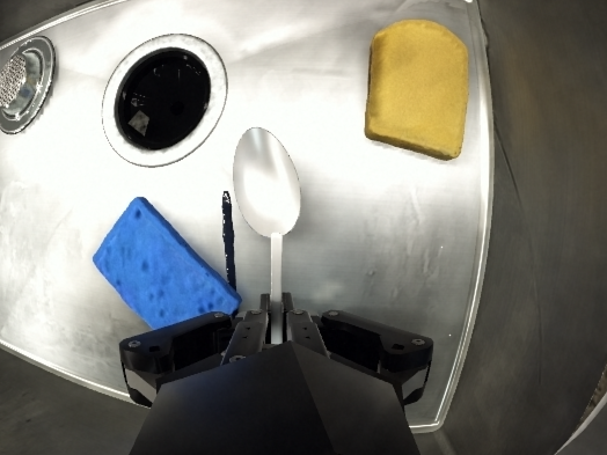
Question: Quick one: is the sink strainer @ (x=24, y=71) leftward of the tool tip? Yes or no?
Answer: yes

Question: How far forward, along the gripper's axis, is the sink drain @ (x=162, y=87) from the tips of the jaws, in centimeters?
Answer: about 6.1 centimeters

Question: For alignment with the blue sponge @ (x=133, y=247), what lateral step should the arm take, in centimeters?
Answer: 10.8 centimeters left

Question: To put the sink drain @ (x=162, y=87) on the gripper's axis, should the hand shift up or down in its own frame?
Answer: up

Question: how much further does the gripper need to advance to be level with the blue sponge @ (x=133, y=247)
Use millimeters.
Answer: about 20 millimeters

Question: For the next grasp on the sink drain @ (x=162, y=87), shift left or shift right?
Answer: left

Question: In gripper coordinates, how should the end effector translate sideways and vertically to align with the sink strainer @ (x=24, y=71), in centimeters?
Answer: 25.0 centimeters left / 20.7 centimeters up

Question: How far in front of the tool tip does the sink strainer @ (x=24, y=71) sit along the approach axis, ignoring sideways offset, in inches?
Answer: about 0.8 inches

